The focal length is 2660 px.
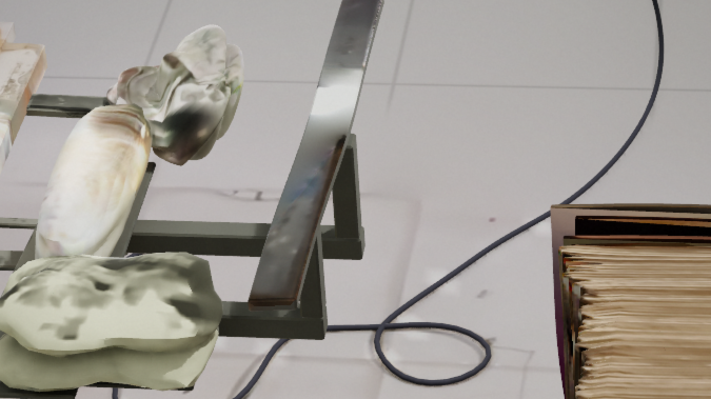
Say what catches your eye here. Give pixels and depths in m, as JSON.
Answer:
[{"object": "grey metal bar", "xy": [319, 165], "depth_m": 2.307}, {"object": "black cable", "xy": [438, 325], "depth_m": 3.583}, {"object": "pale green folded cloth", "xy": [82, 295], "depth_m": 2.297}]

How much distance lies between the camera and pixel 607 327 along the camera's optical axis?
221.1 centimetres

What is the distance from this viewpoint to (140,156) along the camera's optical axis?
249.9 cm

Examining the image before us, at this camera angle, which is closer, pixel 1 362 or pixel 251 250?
pixel 1 362

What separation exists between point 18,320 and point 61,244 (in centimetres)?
11.4

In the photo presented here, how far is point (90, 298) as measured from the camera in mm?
2295

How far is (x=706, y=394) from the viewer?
2.119 meters

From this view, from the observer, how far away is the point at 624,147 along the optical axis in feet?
12.865

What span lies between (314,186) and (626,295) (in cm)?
28.0

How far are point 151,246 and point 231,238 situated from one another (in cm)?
7.8

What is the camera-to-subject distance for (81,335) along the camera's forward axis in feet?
7.397

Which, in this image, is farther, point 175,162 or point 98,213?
point 175,162

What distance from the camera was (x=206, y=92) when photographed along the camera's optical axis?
2548mm

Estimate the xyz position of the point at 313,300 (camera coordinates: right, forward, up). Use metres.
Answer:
(-0.037, 2.345, -0.089)

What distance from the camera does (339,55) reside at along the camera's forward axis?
8.122 ft

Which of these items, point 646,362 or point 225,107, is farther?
point 225,107

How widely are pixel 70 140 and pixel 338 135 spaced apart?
0.973ft

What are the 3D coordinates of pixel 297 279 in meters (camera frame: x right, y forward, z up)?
(-0.047, 2.161, -0.065)
